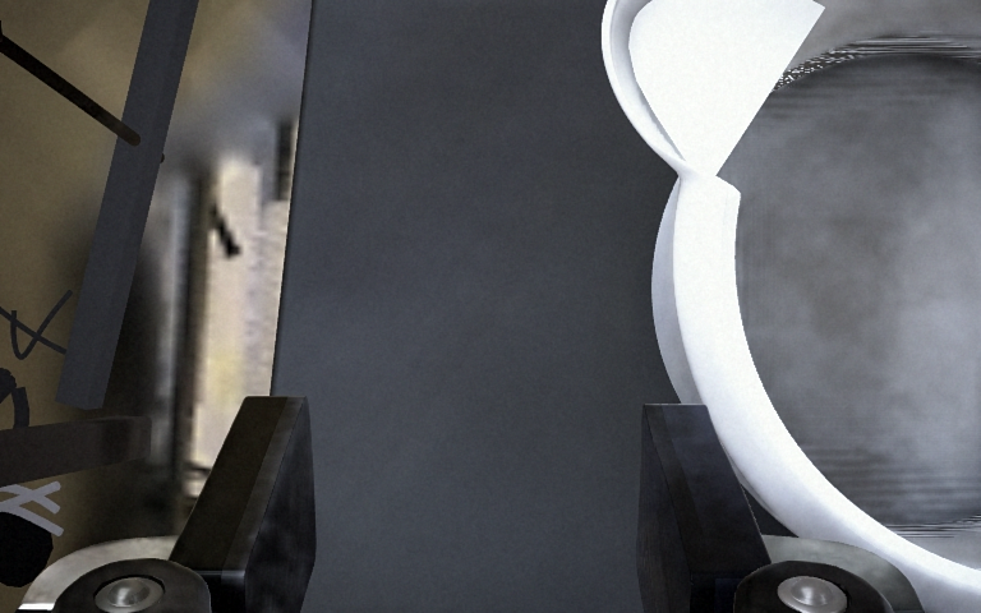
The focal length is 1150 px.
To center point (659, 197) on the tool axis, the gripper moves 0.05 metres right and 0.02 metres down.
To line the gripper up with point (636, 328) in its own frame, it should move 0.05 metres right and 0.06 metres down.
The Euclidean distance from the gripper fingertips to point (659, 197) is 0.23 metres.
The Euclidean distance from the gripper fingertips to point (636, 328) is 0.22 metres.
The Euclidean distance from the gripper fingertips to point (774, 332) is 0.20 metres.
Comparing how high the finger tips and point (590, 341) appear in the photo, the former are lower.
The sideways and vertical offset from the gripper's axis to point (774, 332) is 0.08 metres right and 0.05 metres down.
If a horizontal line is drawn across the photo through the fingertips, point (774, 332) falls above it.
